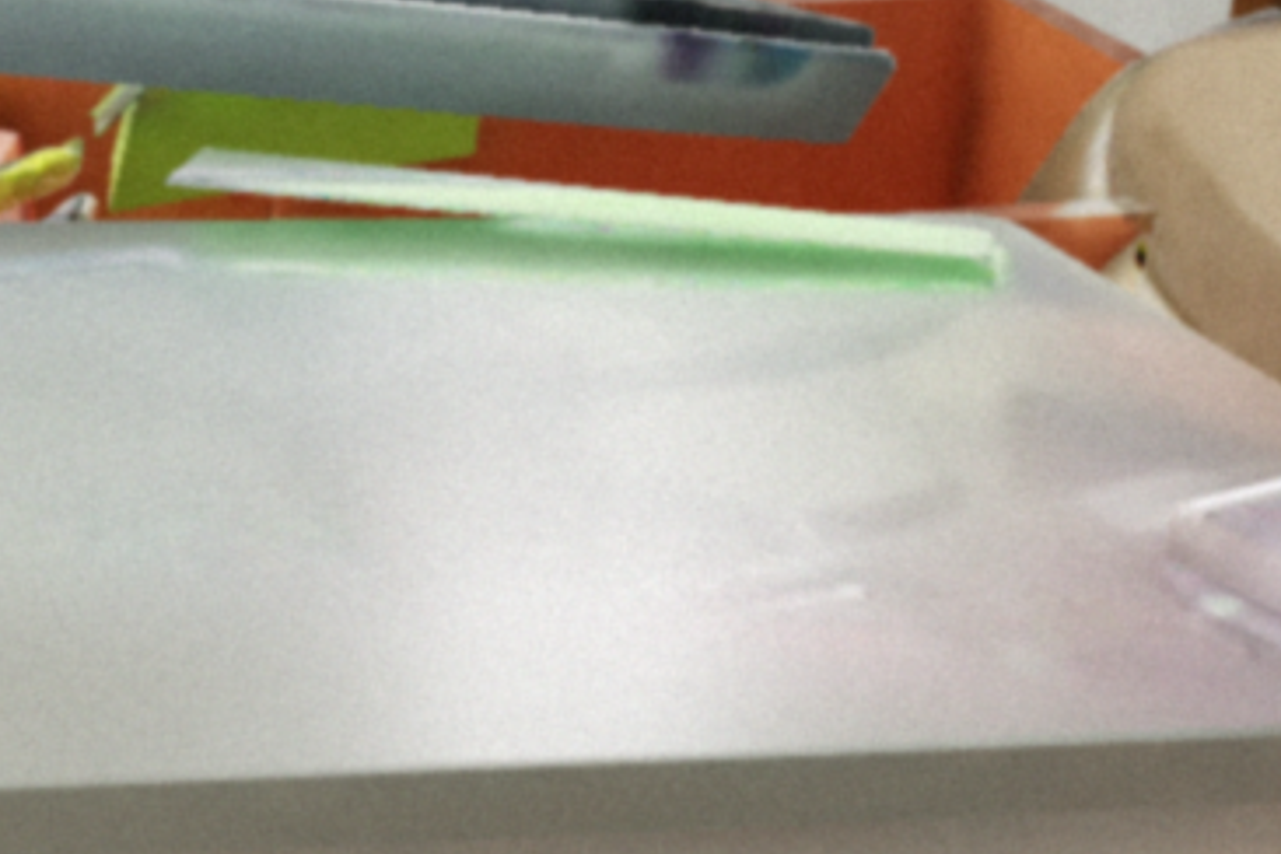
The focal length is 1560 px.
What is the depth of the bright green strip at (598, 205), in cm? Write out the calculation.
True span ~ 15.9 cm
Edge pixels: (182, 165), (993, 243)
Apparent span = sqrt((993 - 182)**2 + (243 - 165)**2) = 815 px
Distance from the camera = focal length * true span / apparent span = 1560 * 15.9 / 815 = 30.4 cm
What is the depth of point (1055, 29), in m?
0.523
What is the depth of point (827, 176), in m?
0.591
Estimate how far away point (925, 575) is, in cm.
19.4
